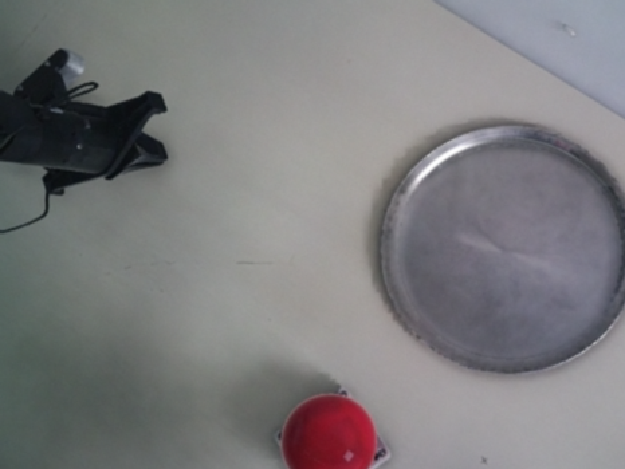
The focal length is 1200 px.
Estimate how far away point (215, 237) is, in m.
1.250
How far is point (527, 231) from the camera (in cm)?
122.9
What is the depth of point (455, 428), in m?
1.180
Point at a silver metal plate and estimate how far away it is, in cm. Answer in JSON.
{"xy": [498, 244], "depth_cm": 122.7}
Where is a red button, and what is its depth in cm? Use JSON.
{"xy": [321, 429], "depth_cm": 111.0}
